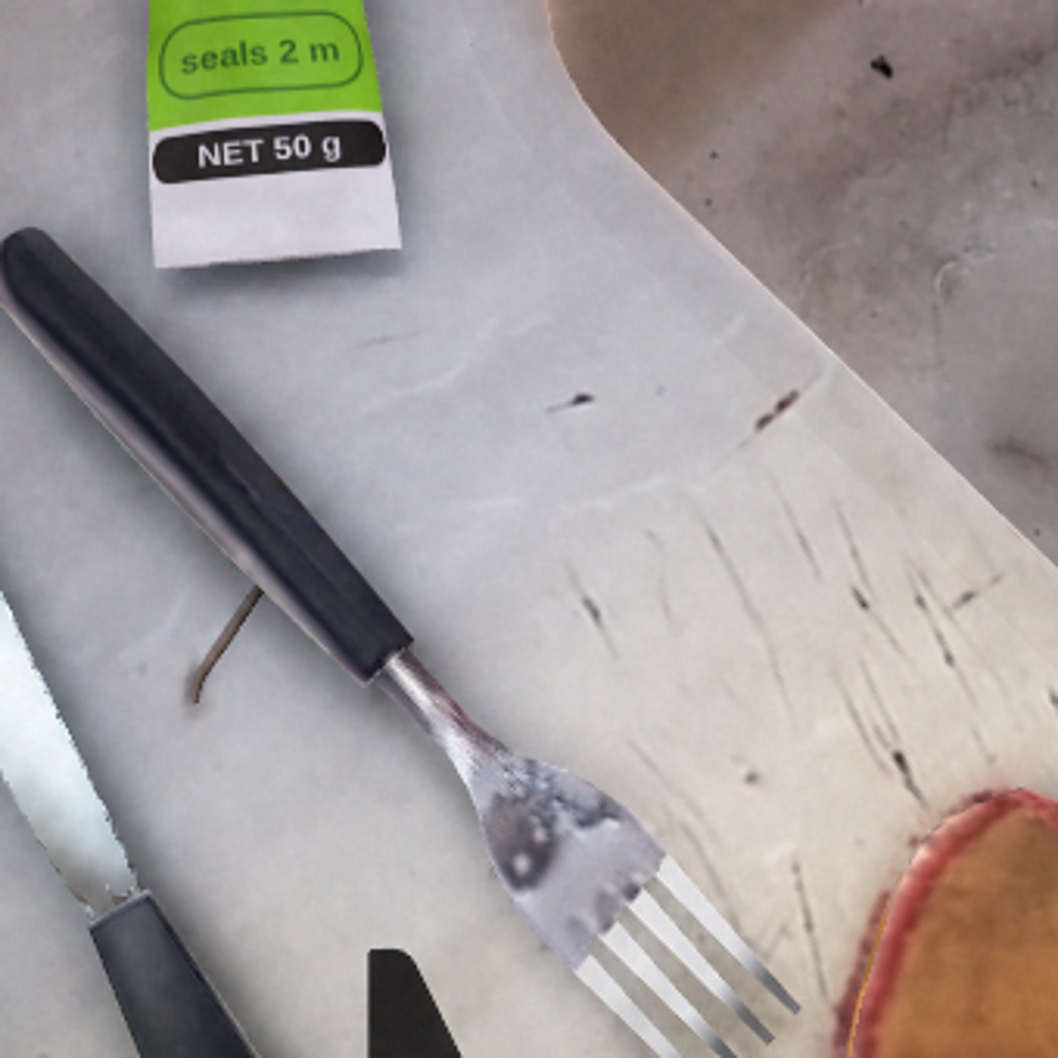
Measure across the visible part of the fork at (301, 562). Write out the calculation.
Actual size ≈ 13.3 cm
Edge pixels: (5, 236), (619, 911)
Size in the image = √((619 - 5)² + (911 - 236)²) = 912 px
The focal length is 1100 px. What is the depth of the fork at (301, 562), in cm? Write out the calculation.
Depth = focal length · actual size / size in the image = 1100 · 13.3 / 912 = 16.0 cm
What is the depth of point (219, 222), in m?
0.17
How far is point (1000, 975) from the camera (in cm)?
14.9
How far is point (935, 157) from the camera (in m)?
0.29
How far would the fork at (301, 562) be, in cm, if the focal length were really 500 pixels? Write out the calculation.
Depth = focal length · actual size / size in the image = 500 · 13.3 / 912 = 7.3 cm
